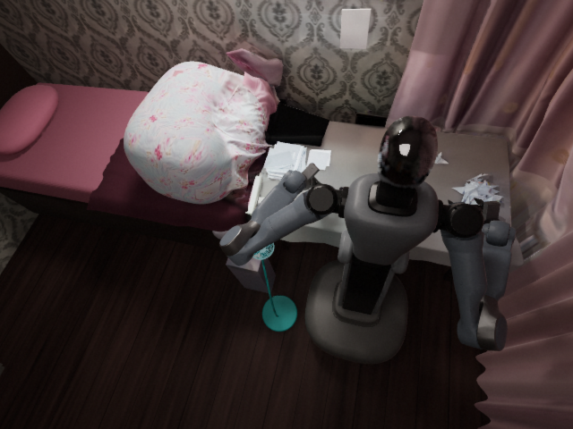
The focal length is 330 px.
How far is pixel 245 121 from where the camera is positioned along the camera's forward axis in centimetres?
162.4

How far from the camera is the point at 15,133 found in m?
1.994

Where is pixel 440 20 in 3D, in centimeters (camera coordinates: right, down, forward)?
(59.3, -75.6, 128.7)

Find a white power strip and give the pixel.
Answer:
(257, 181)

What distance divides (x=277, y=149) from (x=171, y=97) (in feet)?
1.940

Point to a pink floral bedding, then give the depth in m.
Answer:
(191, 146), 1.395 m

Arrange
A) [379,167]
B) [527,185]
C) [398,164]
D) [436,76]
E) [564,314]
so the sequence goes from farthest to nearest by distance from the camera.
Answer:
[527,185], [436,76], [564,314], [379,167], [398,164]

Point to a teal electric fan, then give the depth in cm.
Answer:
(281,320), 207.1 cm

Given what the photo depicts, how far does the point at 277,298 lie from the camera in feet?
7.008

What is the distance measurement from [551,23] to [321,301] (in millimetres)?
1565

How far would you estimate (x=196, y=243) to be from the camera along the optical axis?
224.6 cm

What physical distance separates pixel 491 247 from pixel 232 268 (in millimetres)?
1235

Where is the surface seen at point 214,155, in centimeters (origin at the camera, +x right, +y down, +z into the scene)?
(-32.7, -26.4, 145.1)

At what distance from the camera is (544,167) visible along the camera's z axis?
1480 millimetres

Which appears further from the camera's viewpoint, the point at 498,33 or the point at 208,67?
the point at 208,67

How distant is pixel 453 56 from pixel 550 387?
135.6cm

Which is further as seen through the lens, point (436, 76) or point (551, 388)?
point (436, 76)

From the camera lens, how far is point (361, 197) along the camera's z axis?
0.984 m

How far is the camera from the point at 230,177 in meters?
1.586

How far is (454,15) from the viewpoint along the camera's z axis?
125.6 cm
